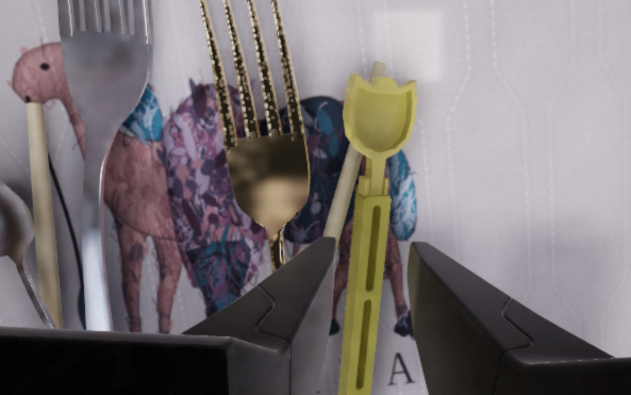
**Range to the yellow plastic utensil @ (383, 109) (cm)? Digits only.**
12.3

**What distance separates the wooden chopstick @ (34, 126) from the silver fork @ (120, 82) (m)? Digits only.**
0.031

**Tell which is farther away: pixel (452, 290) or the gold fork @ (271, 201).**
gold fork @ (271, 201)

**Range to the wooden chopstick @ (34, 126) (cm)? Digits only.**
13.6

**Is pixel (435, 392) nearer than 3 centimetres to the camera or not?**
No

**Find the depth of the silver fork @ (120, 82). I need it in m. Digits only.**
0.131

